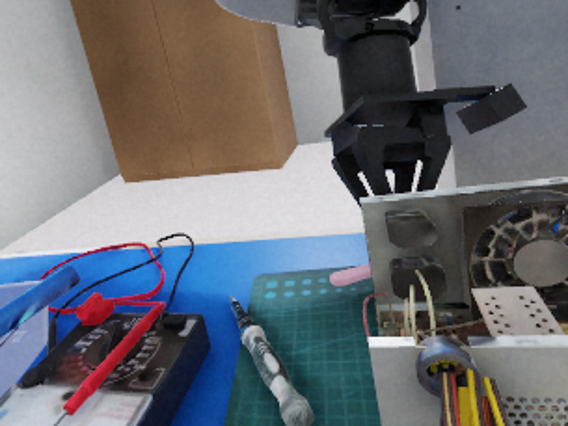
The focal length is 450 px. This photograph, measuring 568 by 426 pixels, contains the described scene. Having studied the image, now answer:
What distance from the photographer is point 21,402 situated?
0.847 ft

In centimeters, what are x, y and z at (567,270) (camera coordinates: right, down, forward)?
(15.5, 2.9, 28.9)

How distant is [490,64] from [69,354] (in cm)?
44.2

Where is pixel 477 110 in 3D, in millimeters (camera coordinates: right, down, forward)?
(149, -84, 379)

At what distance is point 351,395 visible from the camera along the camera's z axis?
0.273m

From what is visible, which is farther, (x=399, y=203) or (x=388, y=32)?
(x=388, y=32)

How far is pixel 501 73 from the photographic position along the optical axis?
45.7 centimetres

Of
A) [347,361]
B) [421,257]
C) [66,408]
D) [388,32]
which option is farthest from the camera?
[388,32]

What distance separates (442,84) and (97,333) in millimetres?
388

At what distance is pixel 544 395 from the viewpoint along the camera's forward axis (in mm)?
180

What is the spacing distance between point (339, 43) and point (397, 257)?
0.555ft

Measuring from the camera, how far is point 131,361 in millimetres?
283

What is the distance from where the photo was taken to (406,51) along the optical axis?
35.2 cm

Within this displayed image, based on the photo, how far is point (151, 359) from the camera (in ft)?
0.924

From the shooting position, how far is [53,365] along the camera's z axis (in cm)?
28.9

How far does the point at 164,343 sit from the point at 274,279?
121 millimetres

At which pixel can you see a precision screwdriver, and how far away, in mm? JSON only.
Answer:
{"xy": [276, 372], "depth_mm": 277}
